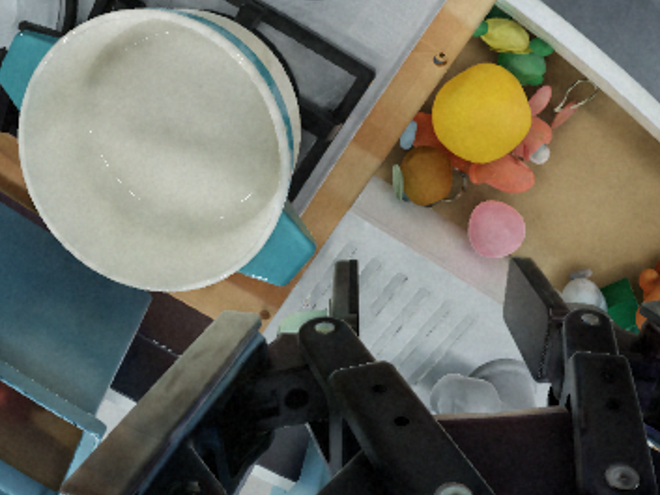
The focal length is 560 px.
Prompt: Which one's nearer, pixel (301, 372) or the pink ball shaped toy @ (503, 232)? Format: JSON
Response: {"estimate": "pixel (301, 372)"}

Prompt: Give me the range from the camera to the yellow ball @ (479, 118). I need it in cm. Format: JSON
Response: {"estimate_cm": 31.7}

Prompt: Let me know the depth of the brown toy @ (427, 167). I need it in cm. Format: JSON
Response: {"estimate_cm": 36.3}

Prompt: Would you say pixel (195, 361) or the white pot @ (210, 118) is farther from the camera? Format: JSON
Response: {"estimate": "white pot @ (210, 118)"}

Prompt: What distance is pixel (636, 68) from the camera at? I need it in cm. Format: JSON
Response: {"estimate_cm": 77.6}

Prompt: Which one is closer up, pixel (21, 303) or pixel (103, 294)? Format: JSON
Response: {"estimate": "pixel (21, 303)"}

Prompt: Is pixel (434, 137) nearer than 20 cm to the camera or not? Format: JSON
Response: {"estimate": false}

